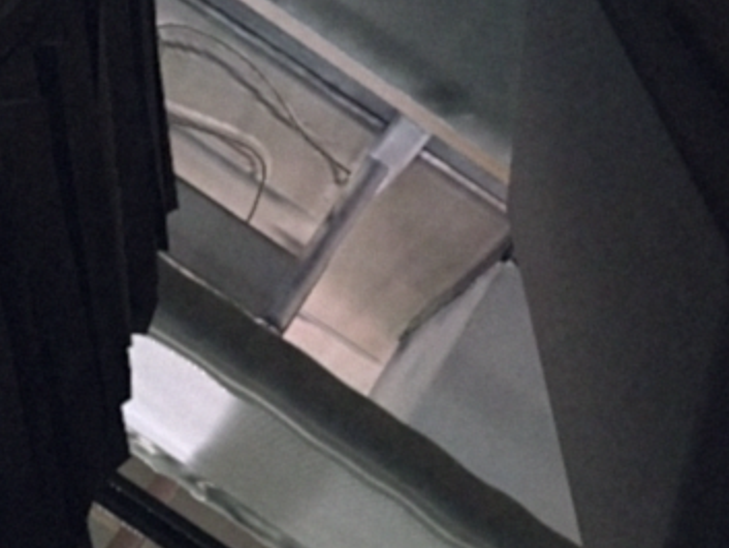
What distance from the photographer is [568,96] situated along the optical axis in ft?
0.210

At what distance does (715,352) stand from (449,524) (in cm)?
10.9

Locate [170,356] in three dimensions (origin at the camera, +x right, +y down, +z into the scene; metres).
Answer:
(-0.035, 0.015, 0.191)

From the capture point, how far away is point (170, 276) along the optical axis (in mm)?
143

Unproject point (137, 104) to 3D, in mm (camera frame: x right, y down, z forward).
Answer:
(-15, -11, 69)

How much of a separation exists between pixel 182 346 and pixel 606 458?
9.4 cm

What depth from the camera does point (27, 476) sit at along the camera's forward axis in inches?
1.83

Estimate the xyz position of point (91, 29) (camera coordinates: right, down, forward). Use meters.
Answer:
(-0.015, -0.014, 0.058)

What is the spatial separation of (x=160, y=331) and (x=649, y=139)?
0.104 metres

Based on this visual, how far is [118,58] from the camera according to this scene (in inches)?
2.56

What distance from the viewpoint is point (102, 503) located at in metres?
1.079

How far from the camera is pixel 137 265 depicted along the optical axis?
0.073 m

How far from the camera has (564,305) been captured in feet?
0.214

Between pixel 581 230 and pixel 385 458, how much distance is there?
87mm

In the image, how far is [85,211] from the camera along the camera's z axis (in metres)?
0.056

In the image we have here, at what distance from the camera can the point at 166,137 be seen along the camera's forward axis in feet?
0.274
